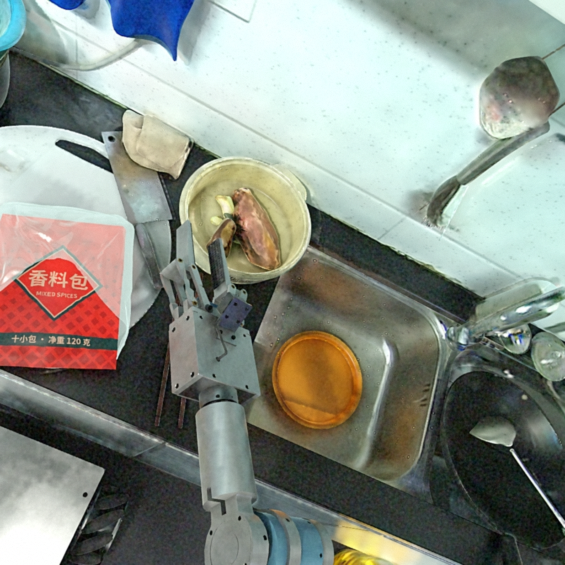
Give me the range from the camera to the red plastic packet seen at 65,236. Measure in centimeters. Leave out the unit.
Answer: 71.7
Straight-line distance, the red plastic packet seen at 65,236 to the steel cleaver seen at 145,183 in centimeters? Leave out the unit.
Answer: 18.5
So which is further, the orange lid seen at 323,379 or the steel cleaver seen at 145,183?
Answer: orange lid
